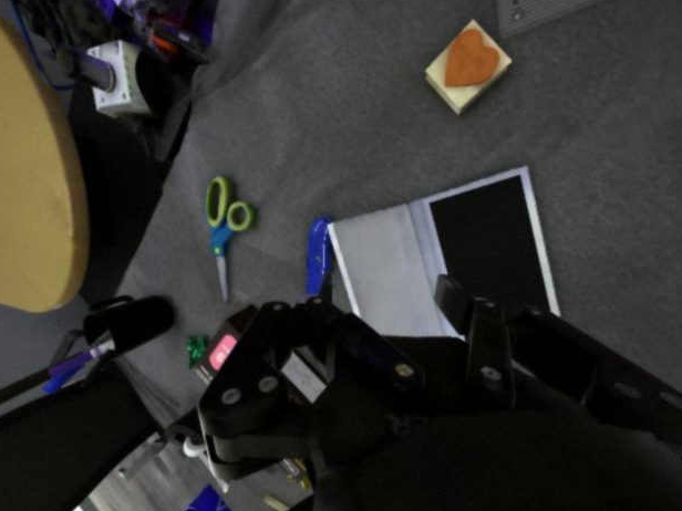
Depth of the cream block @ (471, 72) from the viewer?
Approx. 22cm
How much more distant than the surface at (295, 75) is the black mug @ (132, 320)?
Approx. 10cm
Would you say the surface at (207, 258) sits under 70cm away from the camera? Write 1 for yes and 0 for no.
1
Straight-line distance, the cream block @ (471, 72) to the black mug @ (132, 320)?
Approx. 56cm
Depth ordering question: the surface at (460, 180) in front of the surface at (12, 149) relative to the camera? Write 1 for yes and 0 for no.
1
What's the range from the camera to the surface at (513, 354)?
Approx. 12cm
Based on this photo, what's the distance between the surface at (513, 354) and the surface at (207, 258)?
Approx. 43cm
